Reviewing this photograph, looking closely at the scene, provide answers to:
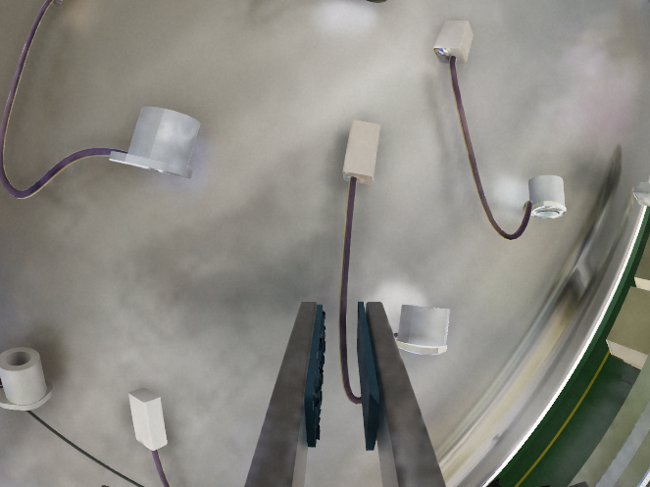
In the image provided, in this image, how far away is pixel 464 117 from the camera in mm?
140

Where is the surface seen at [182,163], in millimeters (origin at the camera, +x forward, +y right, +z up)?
(102, -47, 27)

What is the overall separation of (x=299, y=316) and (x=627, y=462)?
6.05 inches

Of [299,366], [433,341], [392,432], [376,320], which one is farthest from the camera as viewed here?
[433,341]

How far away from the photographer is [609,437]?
0.291 ft

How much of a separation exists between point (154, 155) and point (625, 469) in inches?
8.42

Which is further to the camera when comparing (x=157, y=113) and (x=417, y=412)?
(x=157, y=113)

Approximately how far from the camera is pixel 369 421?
0.230 ft

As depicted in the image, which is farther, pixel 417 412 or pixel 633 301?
pixel 633 301

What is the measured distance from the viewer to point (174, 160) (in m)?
0.098

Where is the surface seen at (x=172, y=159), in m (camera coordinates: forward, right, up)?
(0.097, -0.049, 0.027)

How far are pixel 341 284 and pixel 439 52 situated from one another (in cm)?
12.0

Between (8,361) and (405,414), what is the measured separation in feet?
0.521

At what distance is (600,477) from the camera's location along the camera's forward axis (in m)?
0.080

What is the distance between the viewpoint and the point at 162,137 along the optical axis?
93 millimetres

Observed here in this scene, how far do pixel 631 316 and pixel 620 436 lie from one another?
0.094 meters

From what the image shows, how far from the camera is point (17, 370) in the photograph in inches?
3.39

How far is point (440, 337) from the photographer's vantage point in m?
0.135

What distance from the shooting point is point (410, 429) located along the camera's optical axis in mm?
56

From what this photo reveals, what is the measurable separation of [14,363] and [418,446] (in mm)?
163

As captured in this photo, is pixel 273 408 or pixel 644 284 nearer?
pixel 273 408

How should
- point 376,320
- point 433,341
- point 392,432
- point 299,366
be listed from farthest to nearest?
point 433,341
point 376,320
point 299,366
point 392,432

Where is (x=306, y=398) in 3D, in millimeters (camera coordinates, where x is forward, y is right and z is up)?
(69, -4, -35)
